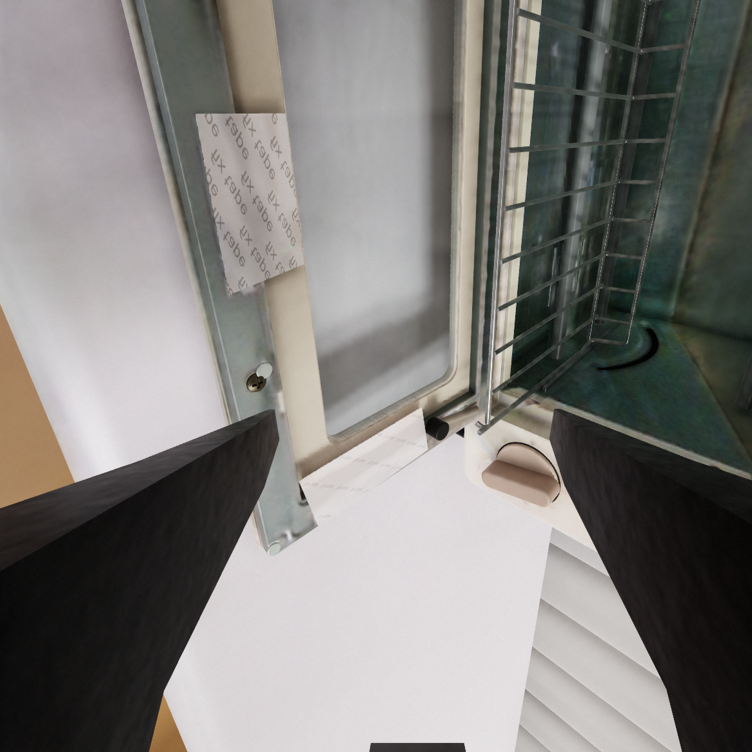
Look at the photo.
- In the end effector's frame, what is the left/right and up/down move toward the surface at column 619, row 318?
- 178 millimetres right, then 75 millimetres down
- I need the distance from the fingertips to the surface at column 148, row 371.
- 105 millimetres
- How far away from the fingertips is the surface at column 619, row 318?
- 317 millimetres
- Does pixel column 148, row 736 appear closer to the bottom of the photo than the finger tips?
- yes
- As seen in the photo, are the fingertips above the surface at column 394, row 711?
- yes
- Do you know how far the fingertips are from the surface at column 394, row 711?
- 427 millimetres
